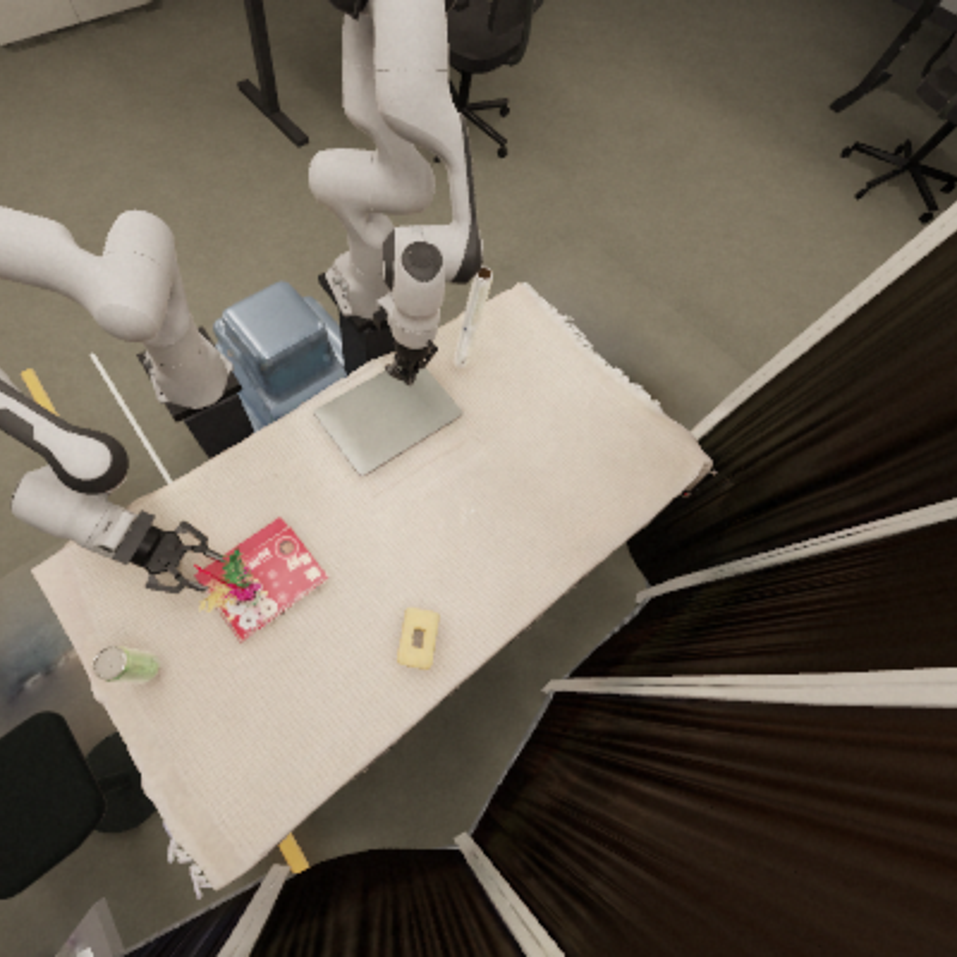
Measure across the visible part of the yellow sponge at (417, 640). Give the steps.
Physical size ≈ 10.8 cm
Edges: (413, 667), (422, 610)
Size in pixels = √((422 - 413)² + (667 - 610)²) = 58 px
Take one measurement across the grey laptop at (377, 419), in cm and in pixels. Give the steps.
Physical size ≈ 29.5 cm
Edges: (337, 444), (437, 382)
Size in pixels = √((437 - 337)² + (444 - 382)²) = 118 px
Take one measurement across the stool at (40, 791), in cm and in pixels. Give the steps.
Physical size ≈ 30.2 cm
Edges: (7, 733), (74, 851)
Size in pixels = √((74 - 7)² + (851 - 733)²) = 136 px
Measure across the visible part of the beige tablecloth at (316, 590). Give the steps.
Physical size ≈ 137.0 cm
Edges: (121, 734), (619, 369)
Size in pixels = √((619 - 121)² + (734 - 369)²) = 617 px
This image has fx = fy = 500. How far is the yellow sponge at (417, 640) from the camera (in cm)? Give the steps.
Depth = focal length · physical size / size in pixels = 500 · 10.8 / 58 = 93.1 cm
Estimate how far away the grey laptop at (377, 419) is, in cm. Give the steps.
Depth = focal length · physical size / size in pixels = 500 · 29.5 / 118 = 125.0 cm
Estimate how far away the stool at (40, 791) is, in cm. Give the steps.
Depth = focal length · physical size / size in pixels = 500 · 30.2 / 136 = 111.0 cm
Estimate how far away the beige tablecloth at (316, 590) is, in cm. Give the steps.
Depth = focal length · physical size / size in pixels = 500 · 137.0 / 617 = 111.0 cm
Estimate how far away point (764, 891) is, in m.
0.514
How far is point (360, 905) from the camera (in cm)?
98.2
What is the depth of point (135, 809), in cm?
145.8
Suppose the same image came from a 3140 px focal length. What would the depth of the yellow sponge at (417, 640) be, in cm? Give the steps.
Depth = focal length · physical size / size in pixels = 3140 · 10.8 / 58 = 584.7 cm
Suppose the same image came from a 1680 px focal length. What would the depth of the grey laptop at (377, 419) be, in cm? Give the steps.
Depth = focal length · physical size / size in pixels = 1680 · 29.5 / 118 = 420.0 cm
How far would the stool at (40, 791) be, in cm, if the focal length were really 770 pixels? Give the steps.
Depth = focal length · physical size / size in pixels = 770 · 30.2 / 136 = 171.0 cm
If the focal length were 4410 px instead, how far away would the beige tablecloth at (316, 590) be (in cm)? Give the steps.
Depth = focal length · physical size / size in pixels = 4410 · 137.0 / 617 = 979.2 cm
